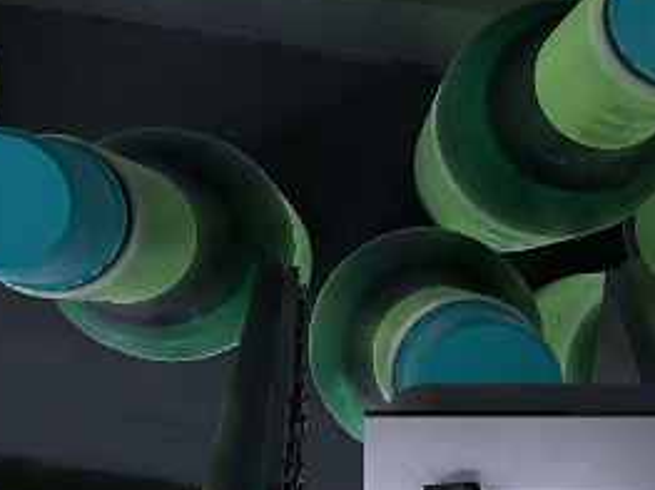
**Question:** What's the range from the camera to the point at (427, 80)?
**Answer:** 15.2 inches

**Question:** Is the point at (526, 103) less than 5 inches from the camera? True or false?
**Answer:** false

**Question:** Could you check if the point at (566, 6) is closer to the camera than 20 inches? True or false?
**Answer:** true

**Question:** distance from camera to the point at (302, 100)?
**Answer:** 15.2 inches

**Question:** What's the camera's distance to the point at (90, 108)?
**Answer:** 15.2 inches

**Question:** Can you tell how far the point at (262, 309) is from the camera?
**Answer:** 7.0 inches

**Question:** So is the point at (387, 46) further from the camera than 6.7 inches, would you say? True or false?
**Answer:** true

